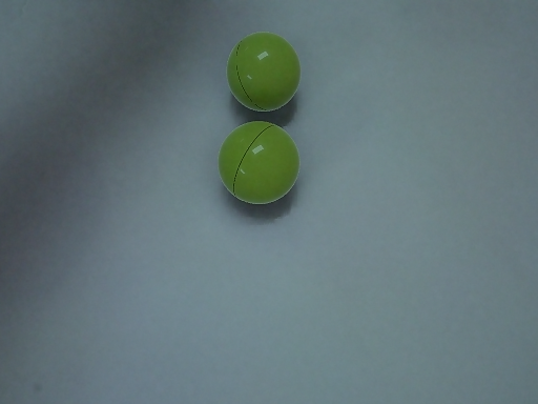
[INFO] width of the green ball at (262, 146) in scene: 3 centimetres.
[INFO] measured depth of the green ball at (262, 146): 13 centimetres.
